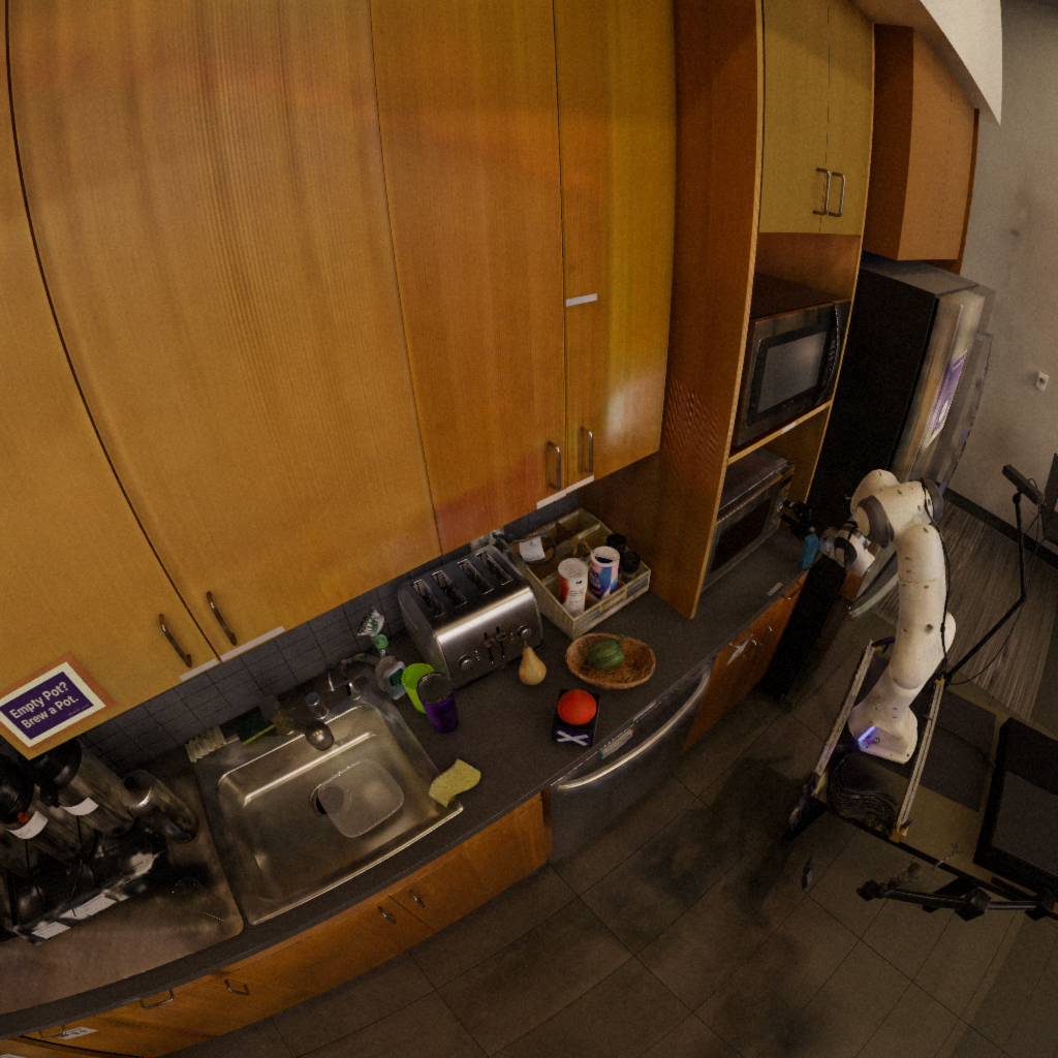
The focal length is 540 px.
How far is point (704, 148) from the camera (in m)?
0.79
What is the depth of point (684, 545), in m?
1.35
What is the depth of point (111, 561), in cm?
60.0
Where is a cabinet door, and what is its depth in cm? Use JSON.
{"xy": [343, 943], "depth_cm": 103.5}
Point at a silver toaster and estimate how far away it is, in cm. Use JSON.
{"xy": [457, 619], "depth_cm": 122.7}
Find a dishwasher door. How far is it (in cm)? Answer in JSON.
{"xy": [636, 748], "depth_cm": 123.1}
